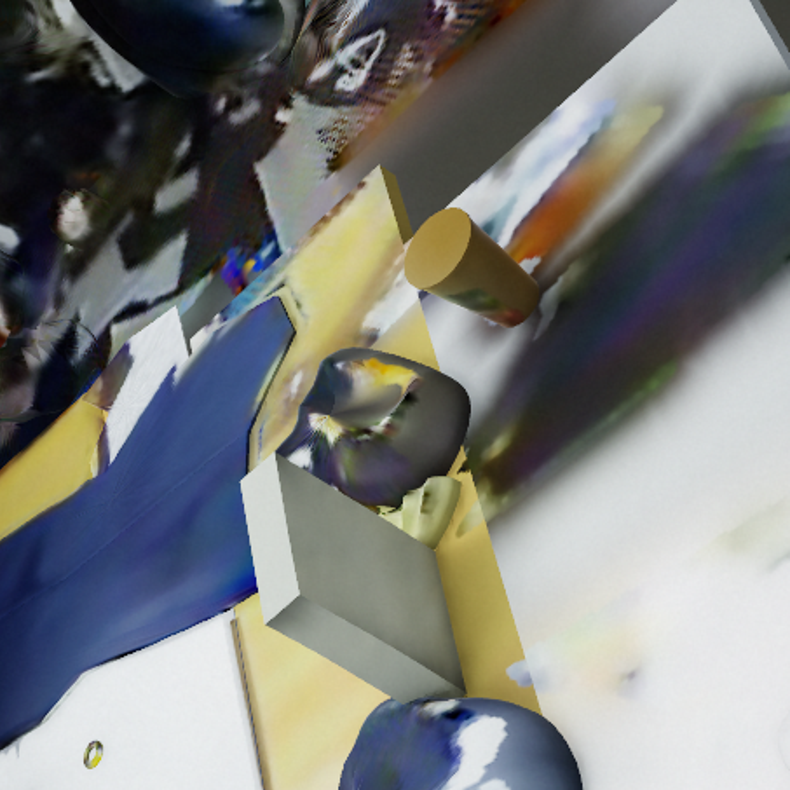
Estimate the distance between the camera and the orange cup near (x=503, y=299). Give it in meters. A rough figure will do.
~2.0 m
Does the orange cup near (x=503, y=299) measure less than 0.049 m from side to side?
No
